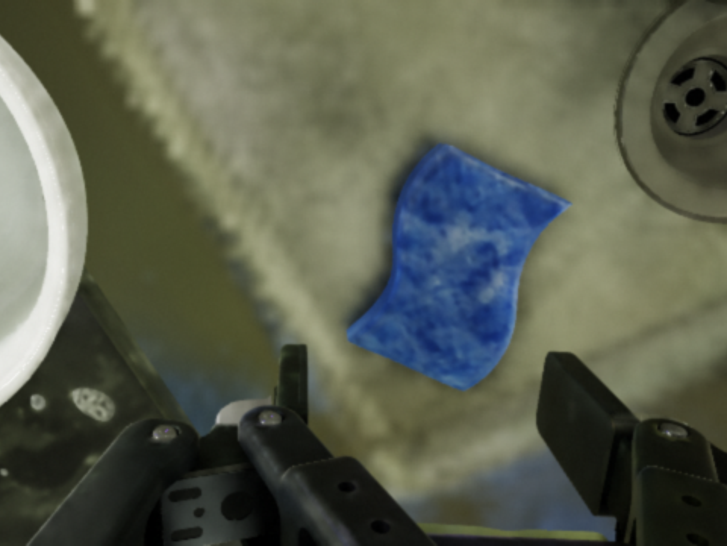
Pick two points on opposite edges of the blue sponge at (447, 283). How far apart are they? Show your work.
Real span ≈ 10.9 cm
Endpoints: (409, 368), (499, 169)
Span in the image = sqrt((499 - 409)^2 + (368 - 169)^2) = 218 px
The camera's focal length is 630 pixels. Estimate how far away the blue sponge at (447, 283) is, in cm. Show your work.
Distance from the camera = focal length * real span / span in the image = 630 * 10.9 / 218 = 31.5 cm
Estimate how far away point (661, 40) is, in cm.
29.9
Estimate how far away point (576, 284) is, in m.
0.33
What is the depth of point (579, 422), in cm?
13.8
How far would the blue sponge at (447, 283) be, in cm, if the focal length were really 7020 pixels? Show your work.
Distance from the camera = focal length * real span / span in the image = 7020 * 10.9 / 218 = 351.0 cm
